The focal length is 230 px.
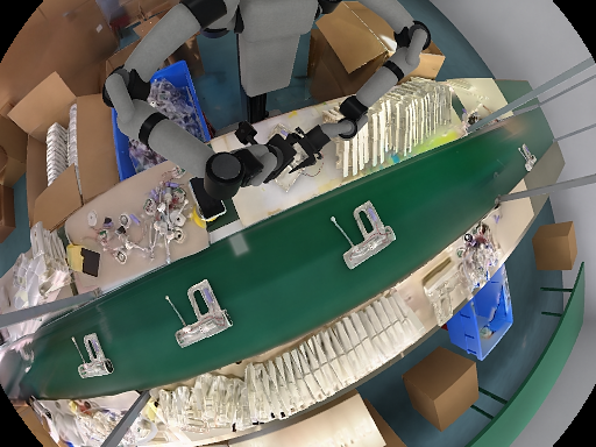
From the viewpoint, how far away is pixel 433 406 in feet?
3.660

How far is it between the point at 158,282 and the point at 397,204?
37.72 inches

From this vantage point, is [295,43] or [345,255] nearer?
[295,43]

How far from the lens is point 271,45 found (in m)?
0.522

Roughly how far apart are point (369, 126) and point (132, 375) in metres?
1.341

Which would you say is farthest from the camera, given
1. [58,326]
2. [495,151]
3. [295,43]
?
[495,151]

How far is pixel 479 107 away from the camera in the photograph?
3.458ft

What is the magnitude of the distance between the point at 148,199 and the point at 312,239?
601 millimetres

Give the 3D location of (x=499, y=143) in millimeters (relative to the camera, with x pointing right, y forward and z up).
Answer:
(1360, 1089, 537)

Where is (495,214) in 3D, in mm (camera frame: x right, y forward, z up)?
(1082, 958, 48)

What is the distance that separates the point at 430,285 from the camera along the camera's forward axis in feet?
2.759

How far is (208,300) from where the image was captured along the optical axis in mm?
712

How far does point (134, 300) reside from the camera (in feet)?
2.241

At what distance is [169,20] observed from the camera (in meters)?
0.260

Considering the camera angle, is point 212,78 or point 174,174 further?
point 212,78

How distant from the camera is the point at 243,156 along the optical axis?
15.32 inches

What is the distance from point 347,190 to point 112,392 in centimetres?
135.4

